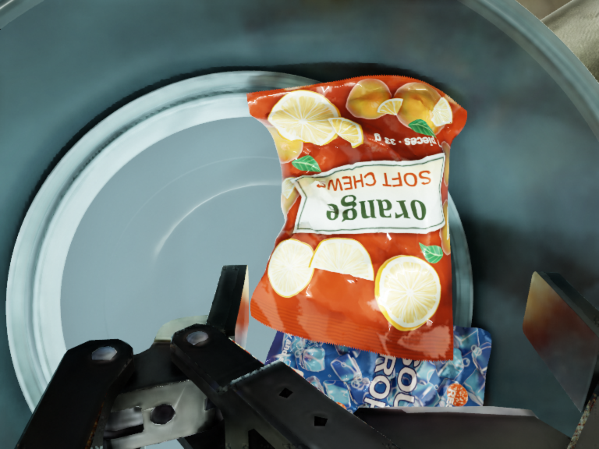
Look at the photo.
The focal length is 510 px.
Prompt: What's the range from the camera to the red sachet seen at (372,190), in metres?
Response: Somewhere near 0.231 m.

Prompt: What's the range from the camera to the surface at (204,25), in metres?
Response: Somewhere near 0.215 m.

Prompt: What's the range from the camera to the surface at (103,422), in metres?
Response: Somewhere near 0.091 m.

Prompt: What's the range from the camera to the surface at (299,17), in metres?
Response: Somewhere near 0.214 m.

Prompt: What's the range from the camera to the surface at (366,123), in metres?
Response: Somewhere near 0.223 m.

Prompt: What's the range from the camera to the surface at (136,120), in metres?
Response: Somewhere near 0.239 m.

